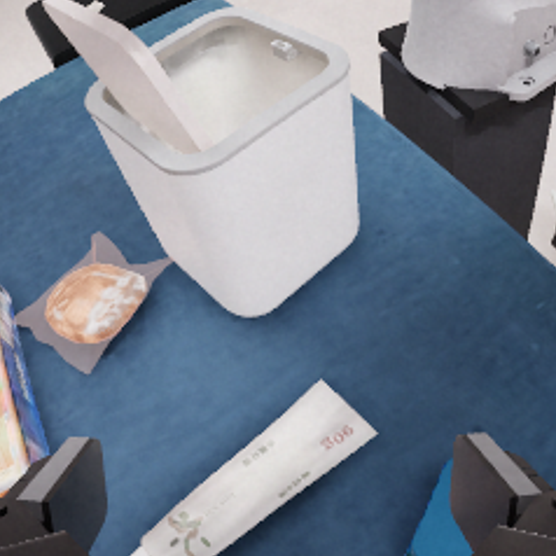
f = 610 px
The distance between the lens and the brown bread seen at (94, 293) is forty-seven centimetres.
The distance between the lens and the white bin seen at (220, 87) is forty-seven centimetres.
The distance between the lens and the point at (206, 24) is forty-one centimetres.
The distance between the lens and the point at (543, 134) is sixty-three centimetres.
The distance between the lens and the point at (258, 391) is forty-two centimetres.
The distance between the lens and the point at (211, 85) is forty-six centimetres.
